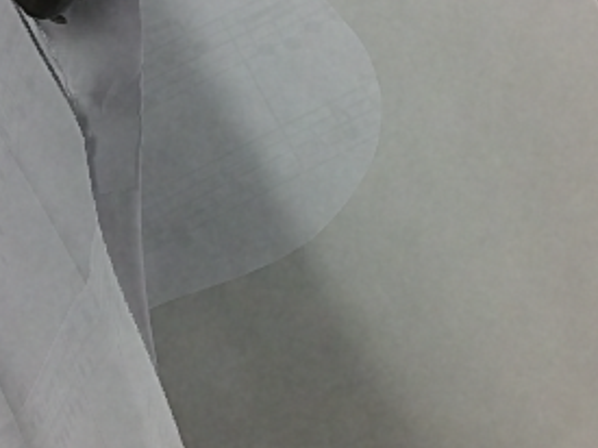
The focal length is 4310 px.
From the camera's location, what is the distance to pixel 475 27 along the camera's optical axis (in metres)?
0.576

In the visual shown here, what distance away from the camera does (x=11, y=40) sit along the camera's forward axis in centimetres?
45.6

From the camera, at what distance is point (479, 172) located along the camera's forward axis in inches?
22.52

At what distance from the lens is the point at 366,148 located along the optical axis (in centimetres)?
57.2

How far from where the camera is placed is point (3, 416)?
53.2 centimetres

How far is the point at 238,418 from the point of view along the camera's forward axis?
1.851ft

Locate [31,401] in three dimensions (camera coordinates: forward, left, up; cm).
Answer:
(52.3, 3.2, -2.1)

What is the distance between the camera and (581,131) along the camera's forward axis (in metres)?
0.573

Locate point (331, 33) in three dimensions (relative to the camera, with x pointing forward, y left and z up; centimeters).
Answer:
(57.6, -0.4, 2.5)

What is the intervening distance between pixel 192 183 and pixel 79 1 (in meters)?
0.150

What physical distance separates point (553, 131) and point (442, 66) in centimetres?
1.7

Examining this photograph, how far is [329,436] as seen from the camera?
56.4 cm

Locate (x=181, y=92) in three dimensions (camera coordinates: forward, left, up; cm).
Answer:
(57.3, 1.6, 1.8)

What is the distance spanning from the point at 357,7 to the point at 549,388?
58 mm

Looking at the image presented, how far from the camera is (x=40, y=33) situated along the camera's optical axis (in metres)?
0.428

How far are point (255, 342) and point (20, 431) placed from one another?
47 mm
